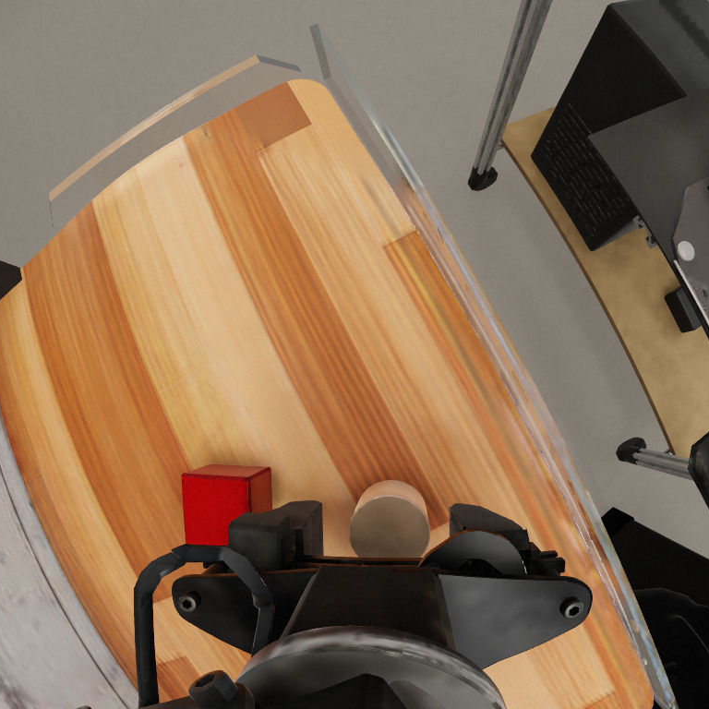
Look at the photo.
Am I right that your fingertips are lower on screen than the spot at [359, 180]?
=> Yes.
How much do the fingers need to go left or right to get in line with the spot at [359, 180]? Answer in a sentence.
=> With respect to the gripper tips, the lateral displacement of the spot at [359, 180] is 1.3 cm left.
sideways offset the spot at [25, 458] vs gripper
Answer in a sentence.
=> For the fingers to line up with the spot at [25, 458], the hand should shift 19.9 cm left.
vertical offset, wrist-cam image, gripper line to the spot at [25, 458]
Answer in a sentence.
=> On the wrist cam picture, the spot at [25, 458] is away from where the fingers aim, vertically, by 1.1 cm up.
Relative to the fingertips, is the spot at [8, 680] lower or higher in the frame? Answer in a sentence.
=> The spot at [8, 680] is lower in the frame.
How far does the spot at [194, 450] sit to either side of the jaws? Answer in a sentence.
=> The side-to-side move that centers the gripper on the spot at [194, 450] is 8.6 cm left.
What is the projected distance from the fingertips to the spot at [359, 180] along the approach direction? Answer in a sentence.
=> The axial distance from the jaws to the spot at [359, 180] is 2.6 cm.
